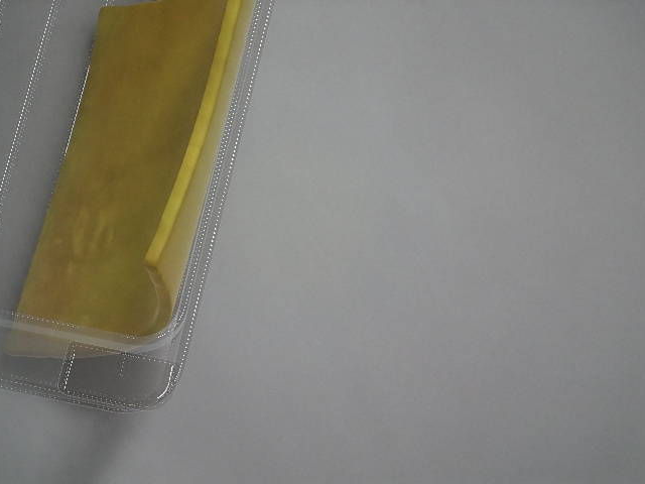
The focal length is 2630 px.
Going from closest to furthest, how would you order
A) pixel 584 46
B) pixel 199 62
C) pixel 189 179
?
pixel 189 179 → pixel 199 62 → pixel 584 46

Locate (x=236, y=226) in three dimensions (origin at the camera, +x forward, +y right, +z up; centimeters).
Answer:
(54.1, -1.8, 0.3)

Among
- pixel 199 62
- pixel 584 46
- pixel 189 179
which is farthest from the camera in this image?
pixel 584 46

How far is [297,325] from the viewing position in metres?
0.532

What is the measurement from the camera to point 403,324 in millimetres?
533

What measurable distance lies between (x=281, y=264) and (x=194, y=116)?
4.1cm

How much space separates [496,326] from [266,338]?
0.047 metres

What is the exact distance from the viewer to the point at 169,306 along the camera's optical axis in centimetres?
47.4

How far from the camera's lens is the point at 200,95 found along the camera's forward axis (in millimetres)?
516

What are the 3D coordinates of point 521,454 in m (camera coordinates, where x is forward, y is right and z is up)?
(0.522, 0.040, -0.042)

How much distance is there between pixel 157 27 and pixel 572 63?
0.089m

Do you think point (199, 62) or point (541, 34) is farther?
point (541, 34)

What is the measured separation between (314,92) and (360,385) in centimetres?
6.6

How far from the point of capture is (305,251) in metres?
0.539

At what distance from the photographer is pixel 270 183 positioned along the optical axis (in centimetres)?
54.5

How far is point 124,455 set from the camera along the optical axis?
1.707 feet

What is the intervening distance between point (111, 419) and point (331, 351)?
4.6cm

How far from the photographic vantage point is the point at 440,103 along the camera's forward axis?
1.813 ft

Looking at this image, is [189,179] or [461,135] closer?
[189,179]

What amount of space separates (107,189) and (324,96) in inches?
2.11

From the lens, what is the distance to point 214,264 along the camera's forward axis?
53.7 centimetres

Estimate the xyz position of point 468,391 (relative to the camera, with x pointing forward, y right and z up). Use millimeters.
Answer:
(527, 29, -30)

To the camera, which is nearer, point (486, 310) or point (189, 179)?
point (189, 179)
